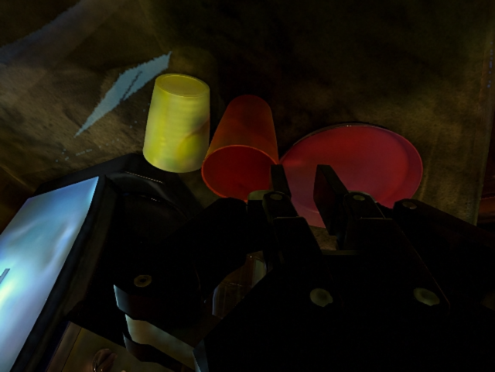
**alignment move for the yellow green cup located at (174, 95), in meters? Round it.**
left 0.09 metres / up 0.02 metres

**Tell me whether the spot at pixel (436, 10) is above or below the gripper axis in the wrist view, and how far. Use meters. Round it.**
up 0.09 metres

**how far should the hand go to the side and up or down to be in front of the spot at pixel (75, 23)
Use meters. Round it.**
left 0.19 metres / up 0.09 metres

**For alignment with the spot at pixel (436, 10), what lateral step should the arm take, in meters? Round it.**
right 0.14 metres

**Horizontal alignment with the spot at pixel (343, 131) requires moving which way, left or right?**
right

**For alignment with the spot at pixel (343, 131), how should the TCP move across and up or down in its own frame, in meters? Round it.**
right 0.09 metres / down 0.03 metres

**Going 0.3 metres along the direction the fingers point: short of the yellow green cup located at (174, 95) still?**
no

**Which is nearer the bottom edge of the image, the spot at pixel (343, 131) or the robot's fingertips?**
the robot's fingertips

